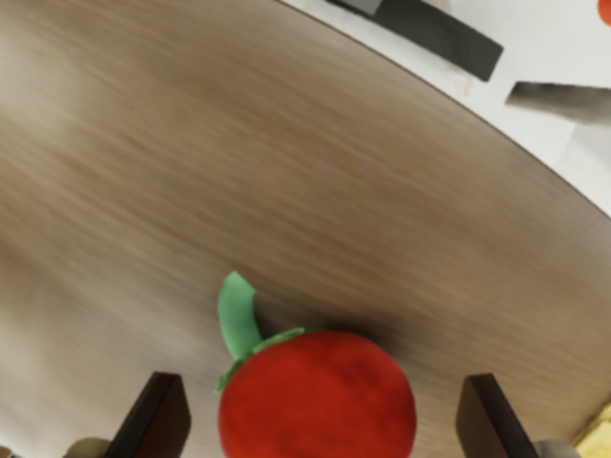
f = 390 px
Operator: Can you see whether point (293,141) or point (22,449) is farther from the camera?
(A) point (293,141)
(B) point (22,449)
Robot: B
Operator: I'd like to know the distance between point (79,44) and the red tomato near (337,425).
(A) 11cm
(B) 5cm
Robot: A
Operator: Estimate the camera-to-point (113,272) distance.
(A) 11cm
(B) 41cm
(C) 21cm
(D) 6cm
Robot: A
